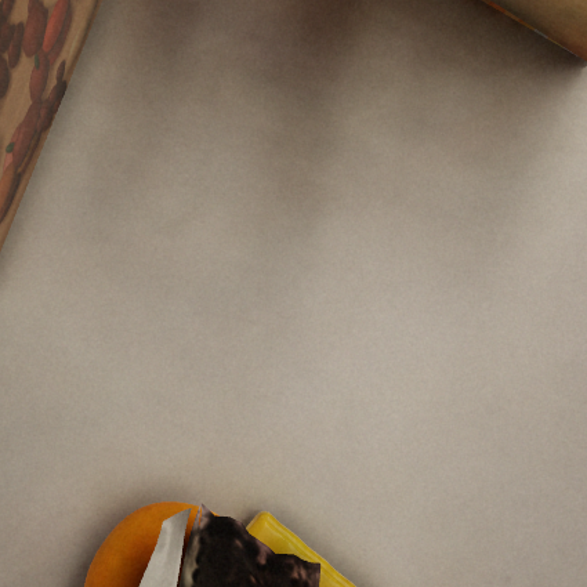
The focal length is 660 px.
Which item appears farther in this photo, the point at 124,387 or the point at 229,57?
the point at 229,57

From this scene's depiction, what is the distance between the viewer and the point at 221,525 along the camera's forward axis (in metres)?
0.170

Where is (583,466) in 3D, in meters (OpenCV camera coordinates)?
(0.098, 0.059, 0.231)

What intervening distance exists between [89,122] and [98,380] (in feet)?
0.292

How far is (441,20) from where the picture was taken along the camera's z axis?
9.99 inches

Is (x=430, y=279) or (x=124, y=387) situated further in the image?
(x=430, y=279)

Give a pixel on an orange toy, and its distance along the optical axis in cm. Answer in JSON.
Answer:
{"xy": [177, 562], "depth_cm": 15.5}

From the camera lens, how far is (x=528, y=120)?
251 millimetres

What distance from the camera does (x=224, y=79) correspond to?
0.783ft

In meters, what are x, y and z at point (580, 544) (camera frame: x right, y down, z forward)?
(0.096, 0.085, 0.226)

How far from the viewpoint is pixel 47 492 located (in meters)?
0.205

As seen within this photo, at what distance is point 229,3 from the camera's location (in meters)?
0.244

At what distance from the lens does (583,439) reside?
233mm

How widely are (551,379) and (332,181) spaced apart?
0.102 metres

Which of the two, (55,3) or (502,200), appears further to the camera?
(502,200)

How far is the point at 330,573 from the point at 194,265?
0.110 m

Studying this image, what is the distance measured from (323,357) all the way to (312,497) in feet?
0.154

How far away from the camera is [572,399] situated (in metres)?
0.235
